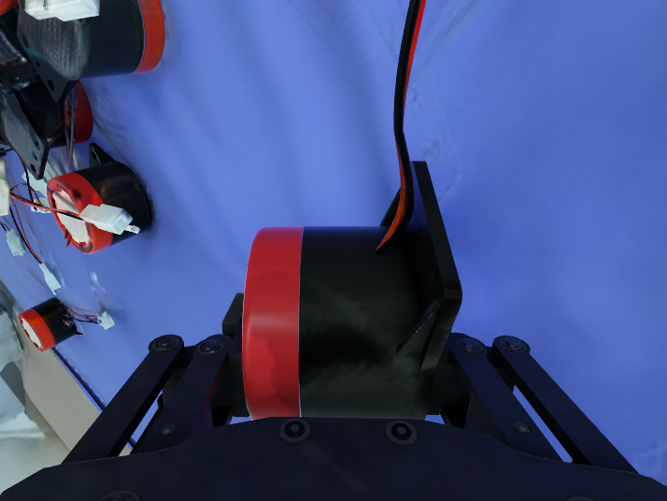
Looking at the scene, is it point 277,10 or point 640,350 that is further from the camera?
point 277,10

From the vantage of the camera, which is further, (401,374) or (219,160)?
(219,160)

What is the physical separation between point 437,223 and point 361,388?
3.9 cm

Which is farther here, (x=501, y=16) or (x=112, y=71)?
(x=112, y=71)

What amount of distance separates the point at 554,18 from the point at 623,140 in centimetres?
3.9

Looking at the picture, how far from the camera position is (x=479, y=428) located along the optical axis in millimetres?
75

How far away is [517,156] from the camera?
130mm

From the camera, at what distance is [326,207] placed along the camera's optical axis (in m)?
0.185

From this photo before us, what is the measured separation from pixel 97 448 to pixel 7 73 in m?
0.251

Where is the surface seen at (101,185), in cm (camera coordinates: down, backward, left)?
(-4.1, -24.3, 14.5)

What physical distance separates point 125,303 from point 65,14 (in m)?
0.261

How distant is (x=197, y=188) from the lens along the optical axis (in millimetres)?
233

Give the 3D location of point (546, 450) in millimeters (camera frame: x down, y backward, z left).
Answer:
(31, -63, -33)

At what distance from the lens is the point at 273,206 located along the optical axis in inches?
8.04

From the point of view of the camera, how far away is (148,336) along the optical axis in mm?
361

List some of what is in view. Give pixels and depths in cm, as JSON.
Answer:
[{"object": "horn", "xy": [39, 322], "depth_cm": 44.0}]

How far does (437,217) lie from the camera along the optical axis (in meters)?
0.079

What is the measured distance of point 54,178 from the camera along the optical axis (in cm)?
23.7
